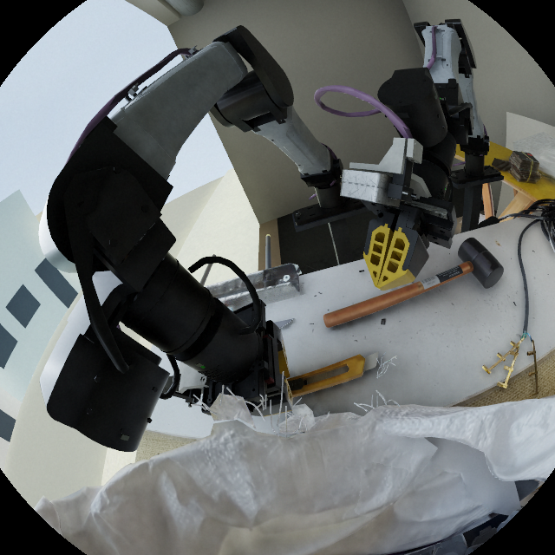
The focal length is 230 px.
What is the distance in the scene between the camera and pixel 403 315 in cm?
27.3

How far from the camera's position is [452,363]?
199 mm

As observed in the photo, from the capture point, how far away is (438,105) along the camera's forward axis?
0.427 ft

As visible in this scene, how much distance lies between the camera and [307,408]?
21.9 centimetres

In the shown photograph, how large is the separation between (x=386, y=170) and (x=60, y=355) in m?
0.241

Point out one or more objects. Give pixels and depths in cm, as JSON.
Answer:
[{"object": "yellow utility knife", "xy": [324, 380], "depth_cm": 24.0}, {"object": "dark grey cable", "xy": [520, 260], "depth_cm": 22.7}, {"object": "black rubber mallet", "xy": [487, 278], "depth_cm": 22.1}]

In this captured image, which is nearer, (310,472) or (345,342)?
(310,472)

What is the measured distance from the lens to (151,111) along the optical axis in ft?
0.331

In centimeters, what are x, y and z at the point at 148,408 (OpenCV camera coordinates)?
(-7.4, 7.5, 10.4)

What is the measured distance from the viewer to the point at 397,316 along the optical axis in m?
0.275

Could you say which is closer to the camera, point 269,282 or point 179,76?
point 179,76

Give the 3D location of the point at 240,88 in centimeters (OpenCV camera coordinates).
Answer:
(-4.3, -21.9, 20.3)

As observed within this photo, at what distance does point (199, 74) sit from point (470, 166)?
0.682 m

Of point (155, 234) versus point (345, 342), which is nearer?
point (155, 234)

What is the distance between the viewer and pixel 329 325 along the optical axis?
0.965ft

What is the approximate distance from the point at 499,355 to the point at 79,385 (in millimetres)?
362

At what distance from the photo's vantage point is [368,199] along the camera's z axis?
0.158m

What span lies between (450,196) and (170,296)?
12.81 inches
